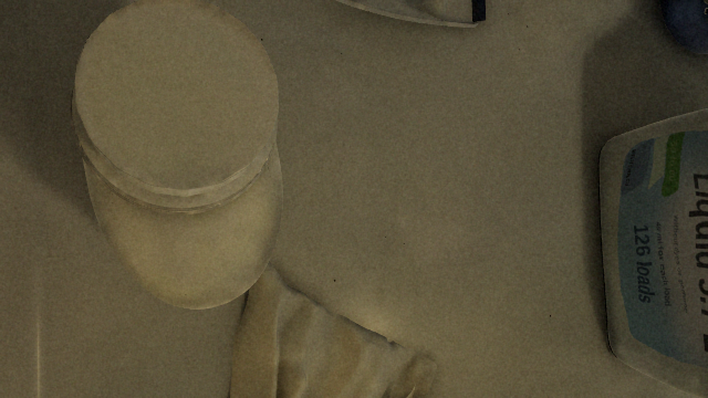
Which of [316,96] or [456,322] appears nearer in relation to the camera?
[316,96]

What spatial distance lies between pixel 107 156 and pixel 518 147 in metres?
0.36

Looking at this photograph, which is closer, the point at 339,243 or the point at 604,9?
the point at 339,243

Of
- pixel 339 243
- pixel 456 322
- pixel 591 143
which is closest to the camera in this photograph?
pixel 339 243

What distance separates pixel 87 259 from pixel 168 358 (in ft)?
0.28

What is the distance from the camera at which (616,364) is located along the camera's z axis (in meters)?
0.49

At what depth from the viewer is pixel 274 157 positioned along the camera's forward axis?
0.23 meters

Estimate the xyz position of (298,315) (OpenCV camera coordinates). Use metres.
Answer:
(-0.039, 0.081, 0.387)

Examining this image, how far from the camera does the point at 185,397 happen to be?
1.236 feet

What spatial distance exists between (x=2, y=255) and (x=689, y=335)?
1.527ft

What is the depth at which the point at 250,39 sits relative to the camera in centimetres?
16.9

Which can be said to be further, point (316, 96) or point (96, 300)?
point (316, 96)

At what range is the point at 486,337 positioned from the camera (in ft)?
1.47

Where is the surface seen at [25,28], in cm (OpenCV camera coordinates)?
(-20.3, -10.6, 34.6)

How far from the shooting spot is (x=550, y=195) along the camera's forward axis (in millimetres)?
465

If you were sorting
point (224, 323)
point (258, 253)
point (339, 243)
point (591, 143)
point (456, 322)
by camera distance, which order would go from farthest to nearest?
point (591, 143) > point (456, 322) > point (339, 243) > point (224, 323) > point (258, 253)

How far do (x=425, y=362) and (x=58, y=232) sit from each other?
270 mm

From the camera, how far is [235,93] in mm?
167

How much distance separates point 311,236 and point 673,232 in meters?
0.27

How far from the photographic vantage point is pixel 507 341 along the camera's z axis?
452 millimetres

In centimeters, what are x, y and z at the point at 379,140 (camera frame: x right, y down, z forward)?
(1.9, -4.3, 41.9)

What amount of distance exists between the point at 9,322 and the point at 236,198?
21.7cm

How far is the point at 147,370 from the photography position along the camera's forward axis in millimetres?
370
